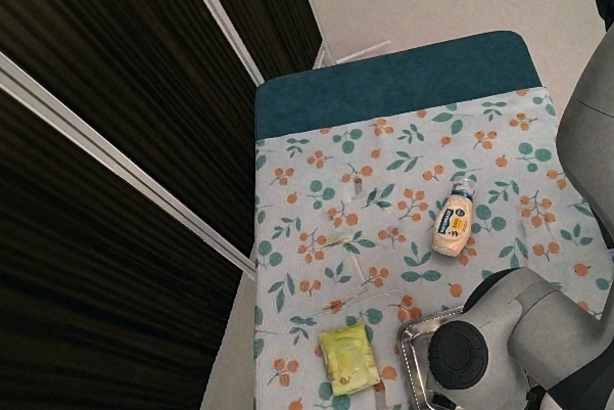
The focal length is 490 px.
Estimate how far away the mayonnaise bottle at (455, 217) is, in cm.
101.0
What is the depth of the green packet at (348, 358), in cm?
88.7
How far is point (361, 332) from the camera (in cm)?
94.3
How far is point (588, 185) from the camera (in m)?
0.467
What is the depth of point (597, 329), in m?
0.491
